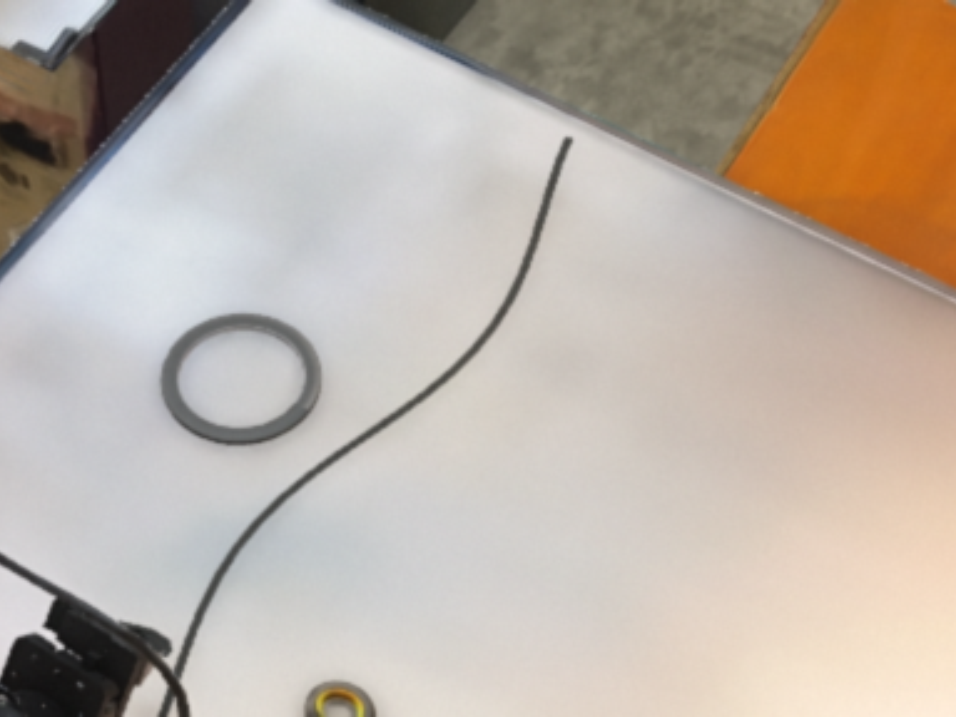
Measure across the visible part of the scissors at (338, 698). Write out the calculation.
True size ≈ 3.7 cm
Edges: (306, 698), (370, 698)
Size in the image = 370 − 306 = 64 px
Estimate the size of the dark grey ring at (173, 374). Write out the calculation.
True size ≈ 9.7 cm
Edges: (159, 379), (320, 379)
Size in the image = 320 − 159 = 161 px
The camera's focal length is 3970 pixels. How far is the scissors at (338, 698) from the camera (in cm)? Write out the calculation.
Distance from the camera = focal length × true size / size in the image = 3970 × 3.7 / 64 = 229.5 cm
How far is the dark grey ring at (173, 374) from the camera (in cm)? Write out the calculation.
Distance from the camera = focal length × true size / size in the image = 3970 × 9.7 / 161 = 239.2 cm
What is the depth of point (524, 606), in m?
2.32
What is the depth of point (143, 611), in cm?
230.9
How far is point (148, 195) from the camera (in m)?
2.50
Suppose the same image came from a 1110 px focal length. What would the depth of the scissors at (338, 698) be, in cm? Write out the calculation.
Distance from the camera = focal length × true size / size in the image = 1110 × 3.7 / 64 = 64.2 cm
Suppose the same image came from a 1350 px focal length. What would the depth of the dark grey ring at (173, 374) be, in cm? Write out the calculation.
Distance from the camera = focal length × true size / size in the image = 1350 × 9.7 / 161 = 81.3 cm
